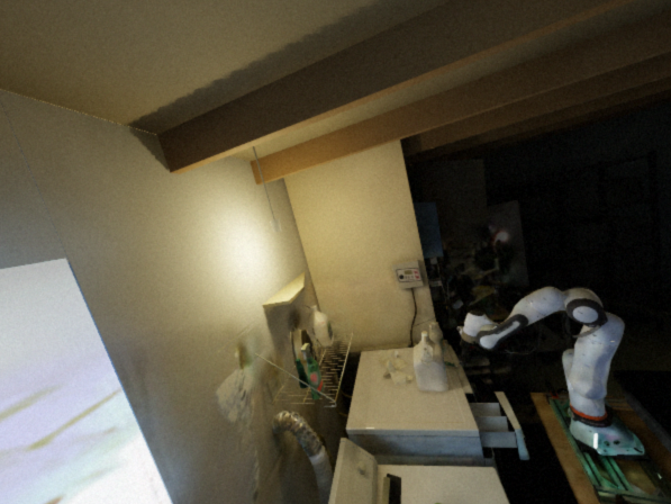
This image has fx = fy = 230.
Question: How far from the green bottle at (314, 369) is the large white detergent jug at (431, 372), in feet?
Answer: 2.2 ft

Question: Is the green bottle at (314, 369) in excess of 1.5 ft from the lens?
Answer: yes

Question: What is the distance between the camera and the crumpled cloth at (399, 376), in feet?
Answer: 4.8 ft

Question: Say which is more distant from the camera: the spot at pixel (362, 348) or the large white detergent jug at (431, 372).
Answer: the spot at pixel (362, 348)

